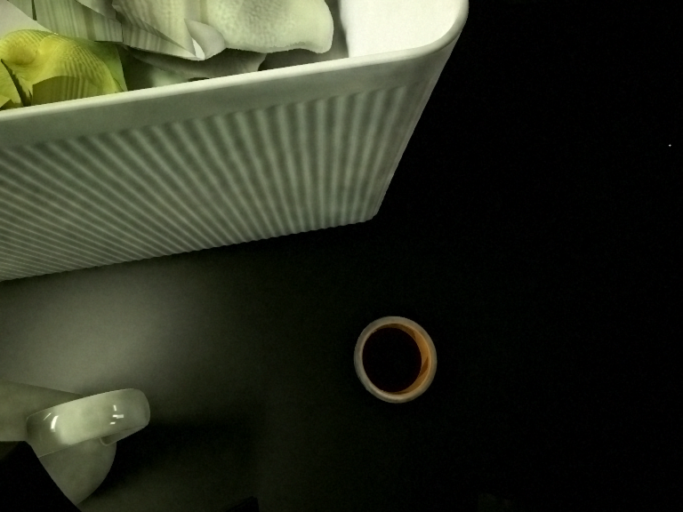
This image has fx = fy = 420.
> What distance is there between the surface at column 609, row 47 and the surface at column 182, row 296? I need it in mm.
Roughly 359 mm in a straight line.
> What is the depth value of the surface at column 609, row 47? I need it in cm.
Approximately 32.2 cm.
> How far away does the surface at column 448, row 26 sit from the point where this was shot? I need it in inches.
Depth: 5.4 in.
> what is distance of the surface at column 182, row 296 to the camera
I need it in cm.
Estimated at 27.0 cm.
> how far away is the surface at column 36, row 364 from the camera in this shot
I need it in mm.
The depth is 259 mm.
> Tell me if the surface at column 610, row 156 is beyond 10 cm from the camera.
yes
